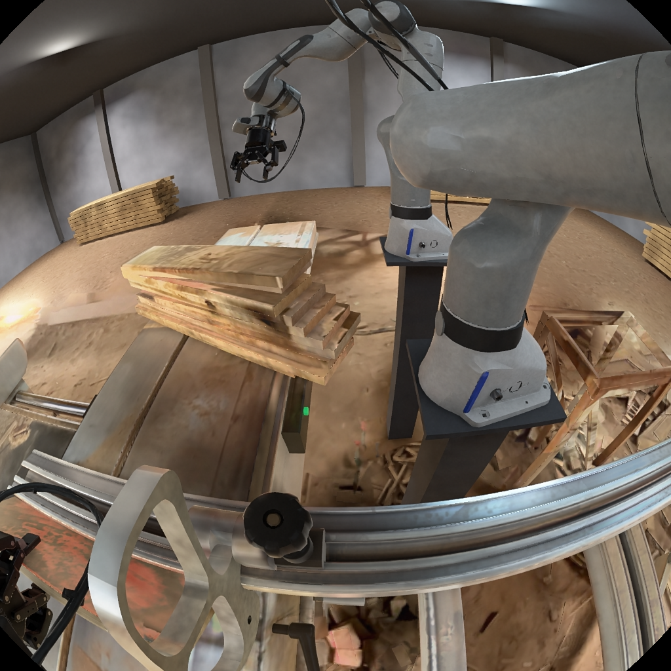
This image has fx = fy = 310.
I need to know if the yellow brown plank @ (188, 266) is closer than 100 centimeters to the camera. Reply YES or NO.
YES
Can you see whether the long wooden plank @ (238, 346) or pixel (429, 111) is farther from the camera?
the long wooden plank @ (238, 346)
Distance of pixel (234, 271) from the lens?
approximately 41.2 centimeters
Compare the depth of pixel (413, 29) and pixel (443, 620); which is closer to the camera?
pixel (443, 620)
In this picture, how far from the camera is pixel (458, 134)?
approximately 18.6 centimeters
